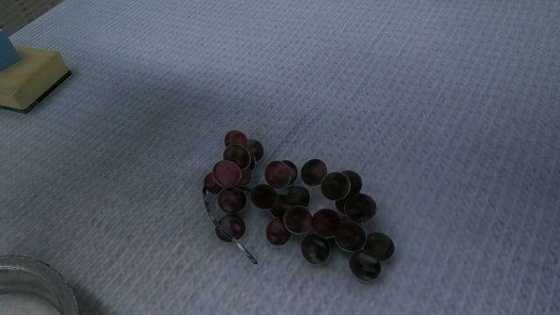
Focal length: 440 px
What's the depth to the point at [244, 213] in centimetres? Just the number.
31.7
Farther one, the point at [355, 11] or the steel bowl at [24, 280]?
point at [355, 11]
What depth would a depth sensor at the camera report for the point at [136, 67] in centimetres? Just the number.
48.0
How far does the dark red grapes at [348, 231] lie from the point of view of this shot in centimetres? Just the number.
25.7
Determine whether the beige rectangular block at [41, 66] or the point at [478, 223] is closer to the camera.
point at [478, 223]
The steel bowl at [24, 280] to the dark red grapes at [348, 231], how far in centimetres? Just the number.
20.0
